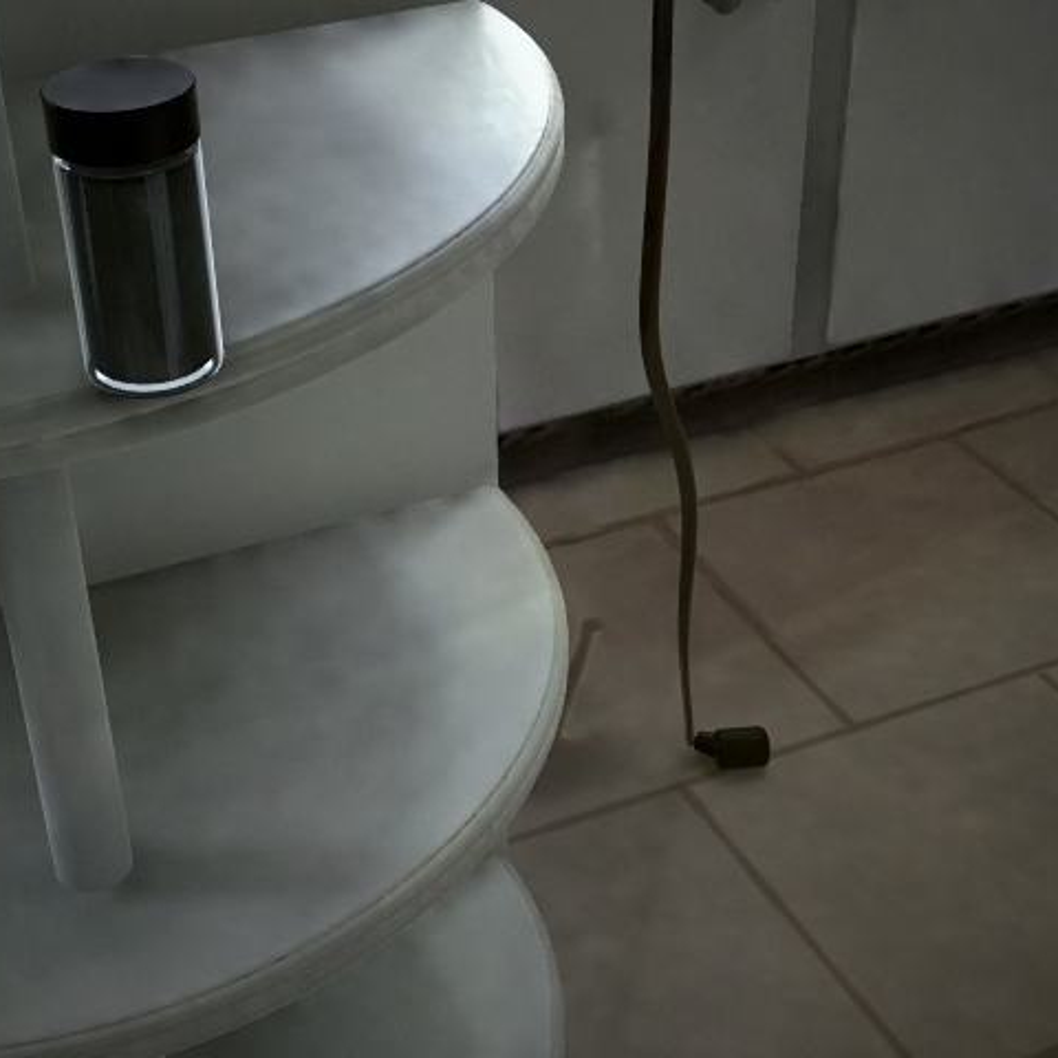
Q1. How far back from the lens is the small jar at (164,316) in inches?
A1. Approx. 21.6 inches.

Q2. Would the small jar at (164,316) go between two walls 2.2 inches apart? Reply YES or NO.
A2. YES.

